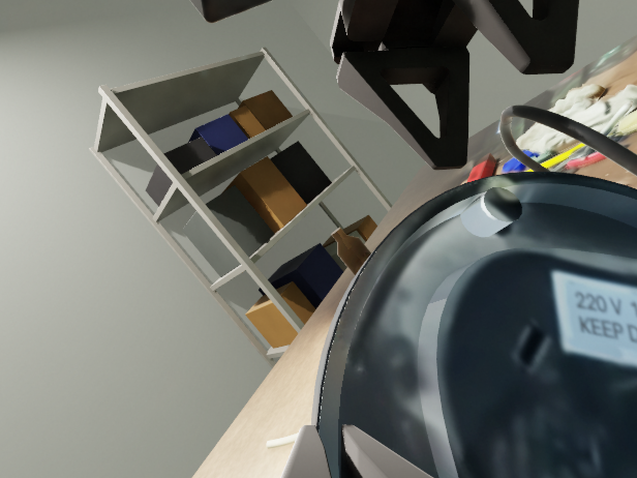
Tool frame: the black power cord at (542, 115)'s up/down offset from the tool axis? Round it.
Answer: A correction of 10 centimeters up.
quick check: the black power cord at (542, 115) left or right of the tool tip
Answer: Should be right.
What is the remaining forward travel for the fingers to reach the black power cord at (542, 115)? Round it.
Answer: Around 9 centimeters forward.
